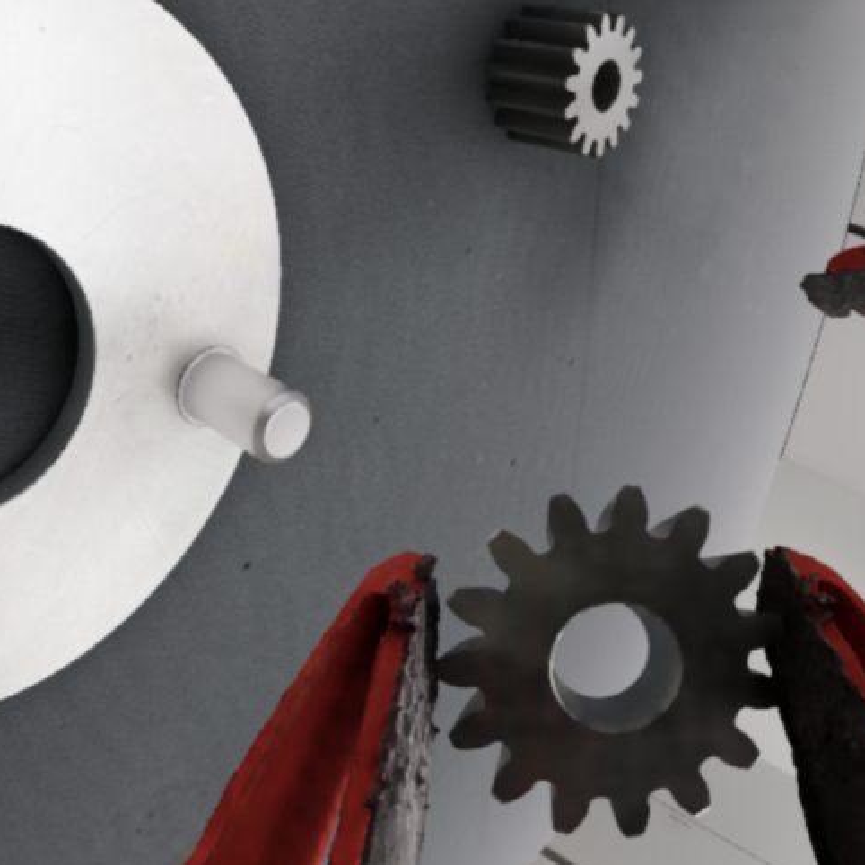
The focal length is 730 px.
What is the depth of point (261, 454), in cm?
12.7
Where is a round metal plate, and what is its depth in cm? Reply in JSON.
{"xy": [144, 216], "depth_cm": 10.9}
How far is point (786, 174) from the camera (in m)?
0.428
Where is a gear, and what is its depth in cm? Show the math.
Location: (648, 756)
Opposite edges: (434, 661), (747, 661)
Size in the image = 747 − 434 = 313 px
Actual size ≈ 3.7 cm
Depth = focal length × actual size ÷ size in the image = 730 × 3.7 ÷ 313 = 8.6 cm
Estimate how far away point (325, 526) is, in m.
0.206
